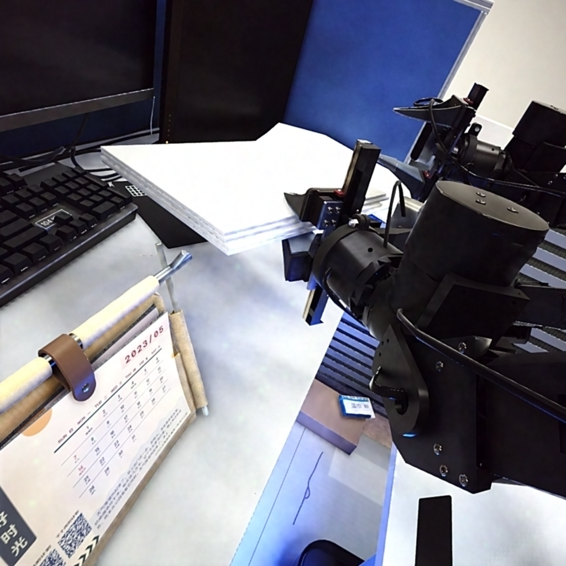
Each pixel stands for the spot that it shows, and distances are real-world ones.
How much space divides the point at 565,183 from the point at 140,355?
0.458 metres

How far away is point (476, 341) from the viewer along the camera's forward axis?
0.150 meters

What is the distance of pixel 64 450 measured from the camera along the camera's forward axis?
0.213 metres

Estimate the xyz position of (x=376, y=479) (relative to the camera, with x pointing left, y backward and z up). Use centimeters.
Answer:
(-30.0, -116.7, -62.9)

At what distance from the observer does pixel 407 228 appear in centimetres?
33.8

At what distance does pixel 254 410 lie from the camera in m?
0.383

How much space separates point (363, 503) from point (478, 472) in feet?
3.735

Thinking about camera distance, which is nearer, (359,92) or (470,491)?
(470,491)

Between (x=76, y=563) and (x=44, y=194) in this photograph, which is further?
(x=44, y=194)

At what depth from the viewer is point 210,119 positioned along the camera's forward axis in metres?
0.756

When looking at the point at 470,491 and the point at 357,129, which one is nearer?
the point at 470,491

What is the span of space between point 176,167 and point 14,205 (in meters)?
0.241

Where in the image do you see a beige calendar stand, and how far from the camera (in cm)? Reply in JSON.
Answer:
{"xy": [118, 418], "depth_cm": 25.2}

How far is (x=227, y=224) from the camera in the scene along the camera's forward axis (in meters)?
0.282

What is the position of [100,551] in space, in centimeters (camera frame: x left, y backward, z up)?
(12.8, -25.6, -18.9)

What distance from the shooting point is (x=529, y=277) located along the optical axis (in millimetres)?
949

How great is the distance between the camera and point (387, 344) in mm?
205

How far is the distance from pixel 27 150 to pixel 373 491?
124.3 centimetres
